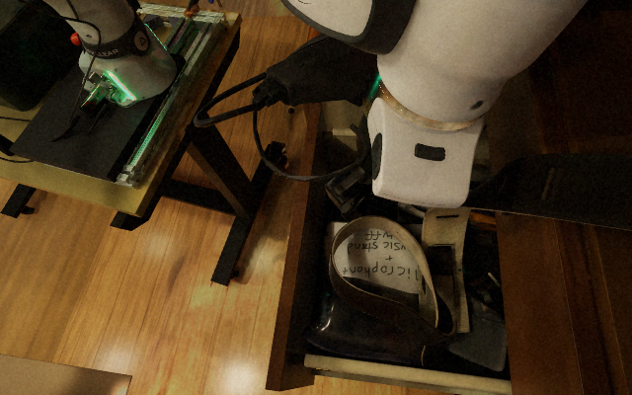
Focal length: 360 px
Determine whether the grey angular slab located at x=489, y=355 is positioned at a distance of less than 90 cm from the camera. Yes
Determine whether the point at x=335, y=6 is positioned at a distance of less than 9 cm from the camera. No
Determine whether the point at x=415, y=331 is positioned at a distance of less than 20 cm from the camera. No
Determine whether the point at x=475, y=14 is positioned at a distance of less than 40 cm from the camera. Yes
Determine whether the point at x=391, y=154 is positioned at a distance of less than 30 cm from the camera. Yes
Determine whether the point at x=12, y=314 is positioned at a distance of less than 100 cm from the camera. No
